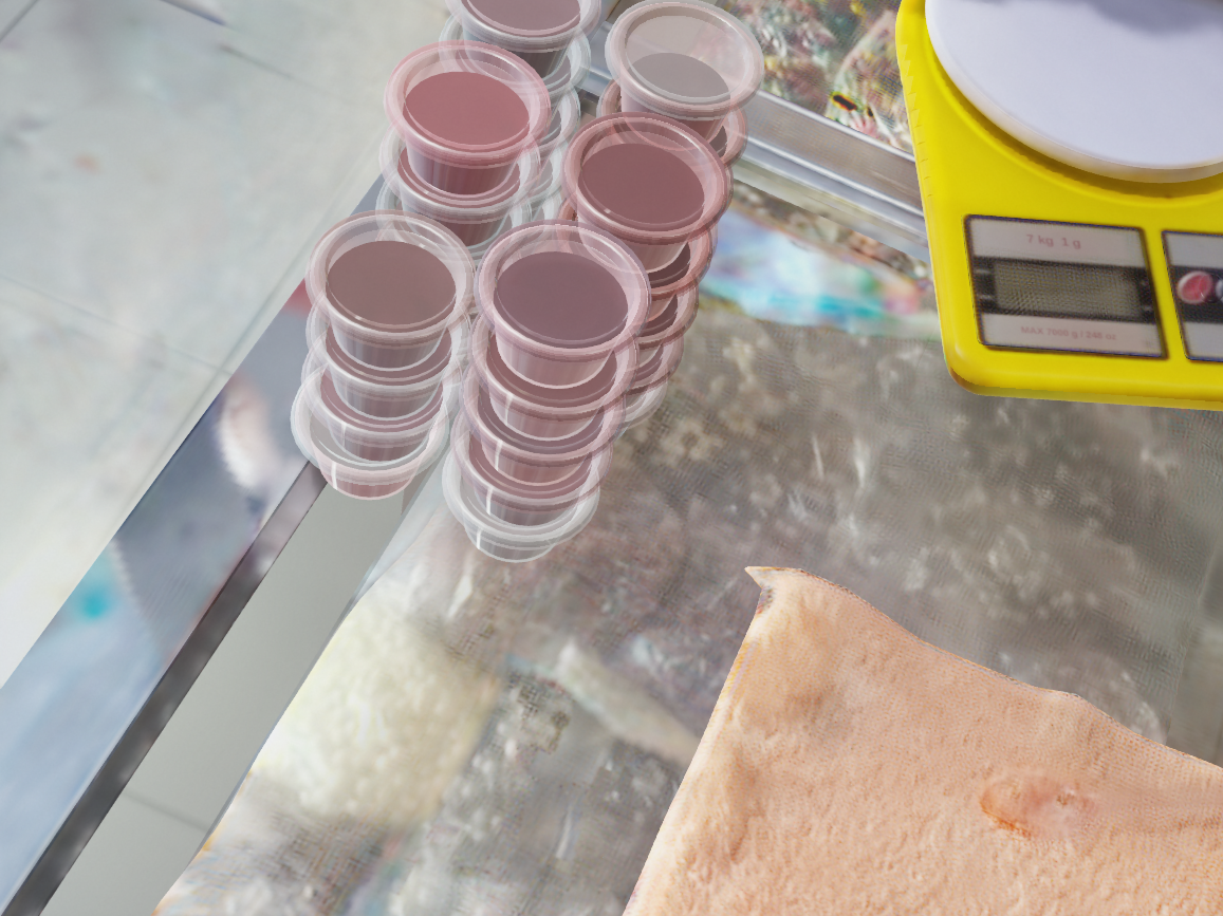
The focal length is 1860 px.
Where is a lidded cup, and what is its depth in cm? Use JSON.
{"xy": [681, 198], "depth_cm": 52.3}
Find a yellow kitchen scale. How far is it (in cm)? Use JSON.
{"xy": [1138, 204], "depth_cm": 69.1}
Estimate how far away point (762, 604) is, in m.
0.580
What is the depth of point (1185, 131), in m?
0.699
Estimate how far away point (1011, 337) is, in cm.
64.8
